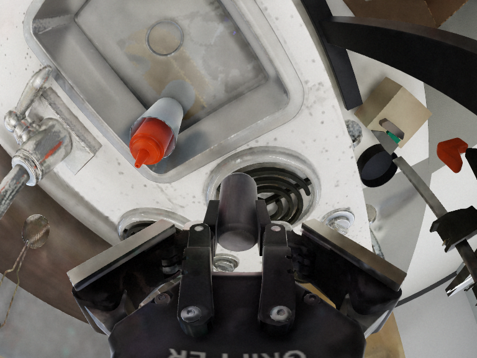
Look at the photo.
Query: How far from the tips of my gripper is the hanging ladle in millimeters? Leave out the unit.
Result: 231
